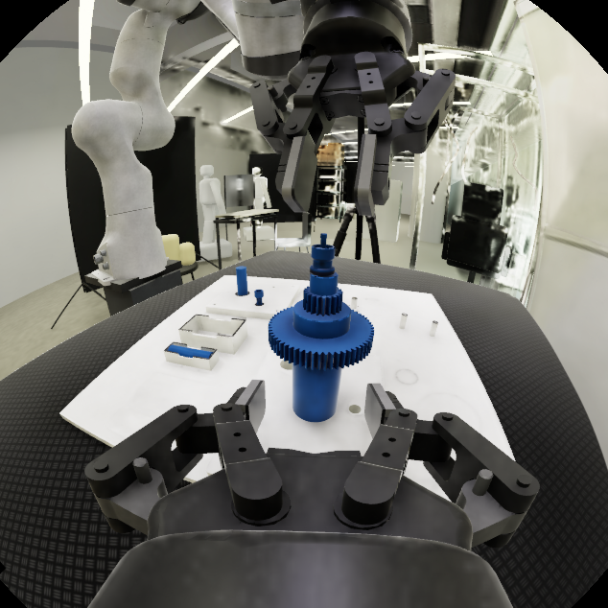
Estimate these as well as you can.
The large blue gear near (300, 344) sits 13.8 cm from the camera.
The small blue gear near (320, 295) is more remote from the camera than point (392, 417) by 4.4 cm.
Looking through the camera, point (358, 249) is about 83.2 cm away.
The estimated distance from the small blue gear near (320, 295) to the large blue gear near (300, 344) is 2.8 cm.
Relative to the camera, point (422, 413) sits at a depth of 19.5 cm.
